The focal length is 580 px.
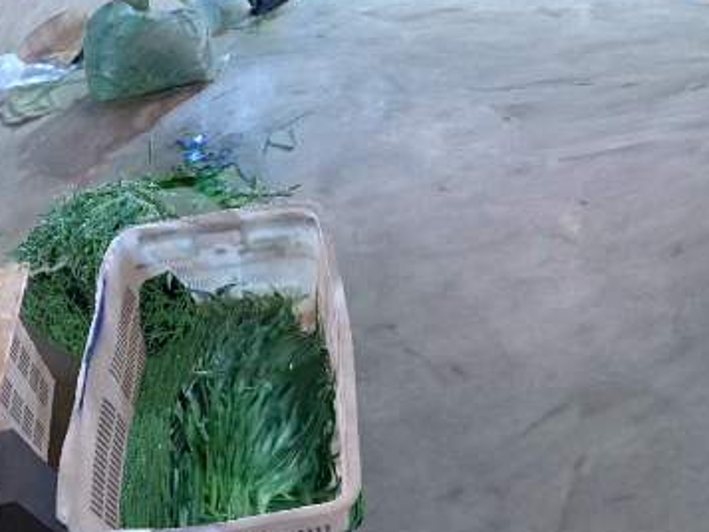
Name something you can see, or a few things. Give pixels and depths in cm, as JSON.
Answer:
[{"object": "white plastic crate", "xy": [92, 469], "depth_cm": 87.2}, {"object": "chives", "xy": [185, 497], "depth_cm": 91.2}]

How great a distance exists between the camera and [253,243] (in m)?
1.24

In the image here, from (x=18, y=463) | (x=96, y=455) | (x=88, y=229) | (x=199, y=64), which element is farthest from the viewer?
(x=199, y=64)

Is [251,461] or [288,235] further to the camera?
[288,235]

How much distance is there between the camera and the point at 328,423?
1.04m

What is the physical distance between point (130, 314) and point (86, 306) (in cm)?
20.1

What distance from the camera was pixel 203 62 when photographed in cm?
237.5

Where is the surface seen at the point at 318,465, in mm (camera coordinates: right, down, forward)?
(-62, 351, 980)

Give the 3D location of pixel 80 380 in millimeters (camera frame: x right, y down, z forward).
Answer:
(-472, 194, 909)

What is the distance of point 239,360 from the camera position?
3.850 feet

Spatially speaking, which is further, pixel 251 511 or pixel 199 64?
pixel 199 64

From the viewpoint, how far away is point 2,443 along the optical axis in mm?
813

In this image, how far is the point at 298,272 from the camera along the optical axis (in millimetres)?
1305

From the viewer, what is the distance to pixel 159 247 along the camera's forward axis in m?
1.21

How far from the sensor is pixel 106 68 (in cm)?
221.6

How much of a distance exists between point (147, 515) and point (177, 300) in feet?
1.69

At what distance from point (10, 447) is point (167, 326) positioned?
18.74 inches

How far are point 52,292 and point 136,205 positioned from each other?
0.31 m
